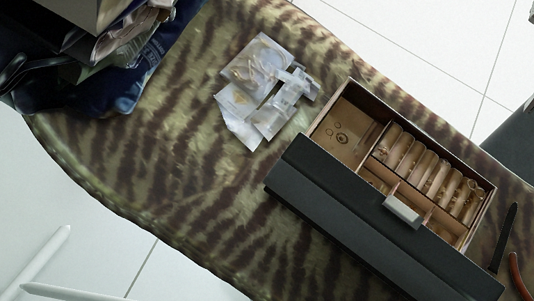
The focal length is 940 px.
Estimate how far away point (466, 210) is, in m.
0.977
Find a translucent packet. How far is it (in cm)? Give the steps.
Position in the image: (288, 99)
Opposite edges: (278, 91), (294, 103)
Span in the image = sqrt((294 - 278)^2 + (103 - 91)^2) = 20 px
Actual span: about 2.2 cm
Depth = focal length * actual span / span in the image = 940 * 2.2 / 20 = 103.4 cm
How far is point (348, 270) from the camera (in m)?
0.945
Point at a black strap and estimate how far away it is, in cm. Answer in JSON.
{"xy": [511, 219], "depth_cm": 105.1}
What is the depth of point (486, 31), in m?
2.461
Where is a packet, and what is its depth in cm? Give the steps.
Position in the image: (236, 97)
Opposite edges: (221, 89), (251, 113)
Span in the image = sqrt((251 - 221)^2 + (113 - 89)^2) = 38 px
Actual span: about 4.0 cm
Depth = focal length * actual span / span in the image = 940 * 4.0 / 38 = 98.9 cm
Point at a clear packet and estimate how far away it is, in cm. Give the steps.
Position in the image: (267, 118)
Opposite edges: (262, 106), (283, 125)
Span in the image = sqrt((283 - 262)^2 + (125 - 106)^2) = 28 px
Actual span: about 3.1 cm
Depth = focal length * actual span / span in the image = 940 * 3.1 / 28 = 104.1 cm
